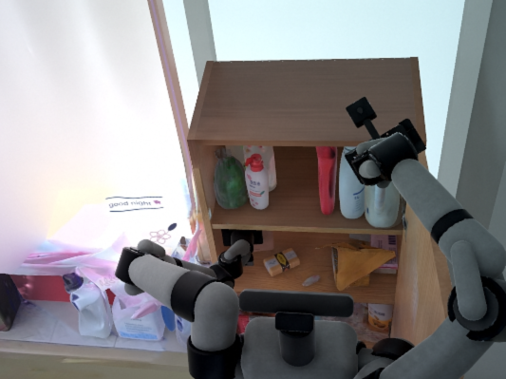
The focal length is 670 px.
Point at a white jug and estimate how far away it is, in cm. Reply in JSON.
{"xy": [93, 324], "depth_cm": 211.0}
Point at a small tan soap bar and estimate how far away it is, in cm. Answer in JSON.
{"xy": [280, 259], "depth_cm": 186.8}
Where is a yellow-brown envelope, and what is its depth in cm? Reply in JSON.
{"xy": [356, 264], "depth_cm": 176.2}
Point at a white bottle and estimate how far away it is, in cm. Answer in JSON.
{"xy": [256, 191], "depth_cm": 161.5}
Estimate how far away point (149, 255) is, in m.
1.335
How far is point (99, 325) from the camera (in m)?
2.112
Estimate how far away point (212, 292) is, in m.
1.129
